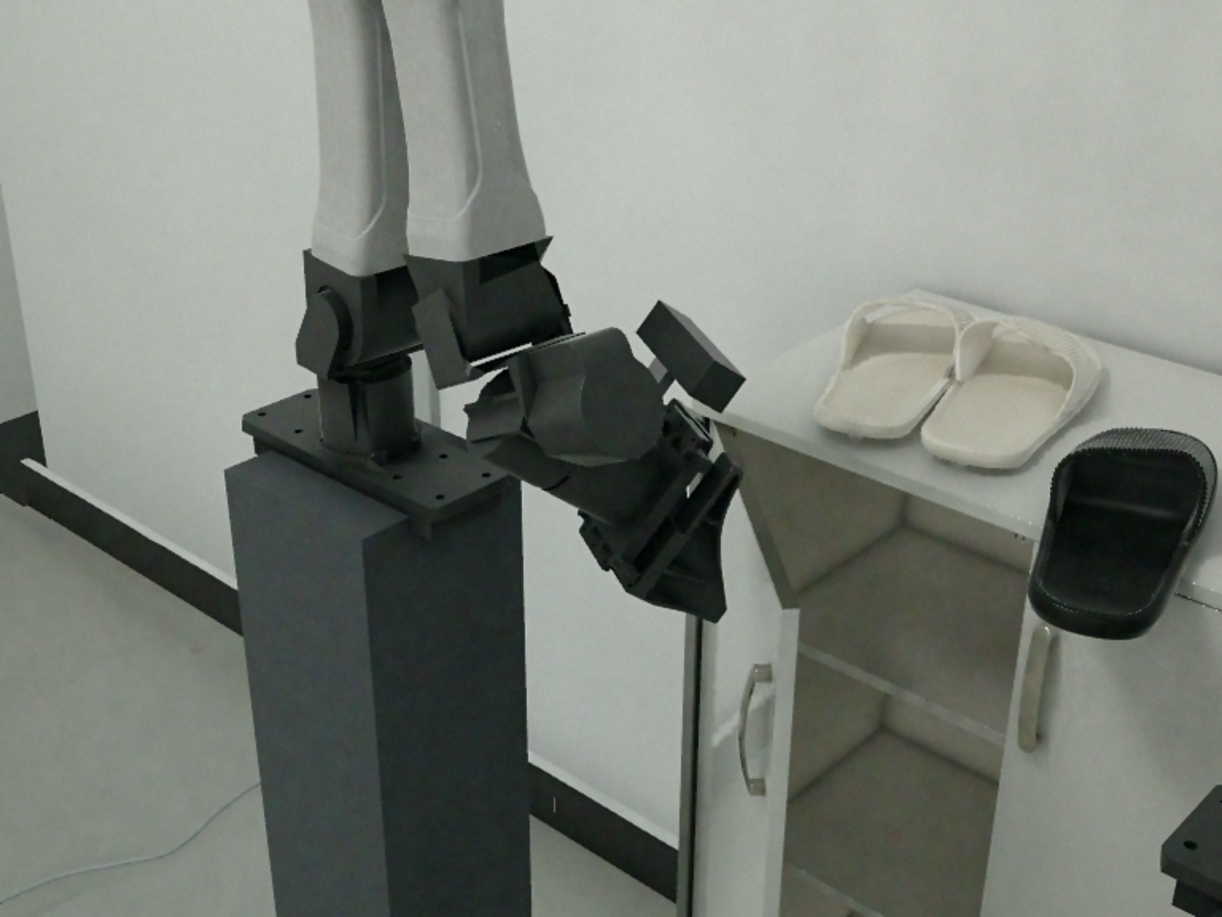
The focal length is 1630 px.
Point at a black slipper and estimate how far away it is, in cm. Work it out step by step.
Pixel: (1144, 529)
Endpoints: (1045, 513), (1194, 548)
Span in the image = sqrt((1194 - 1045)**2 + (548 - 513)**2) = 153 px
True span ~ 9.4 cm
Depth = focal length * true span / span in the image = 1630 * 9.4 / 153 = 100.1 cm
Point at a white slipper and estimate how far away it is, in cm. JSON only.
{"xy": [914, 368], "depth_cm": 128.9}
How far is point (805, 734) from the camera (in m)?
1.56
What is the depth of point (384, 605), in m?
1.04
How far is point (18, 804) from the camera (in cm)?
219.6
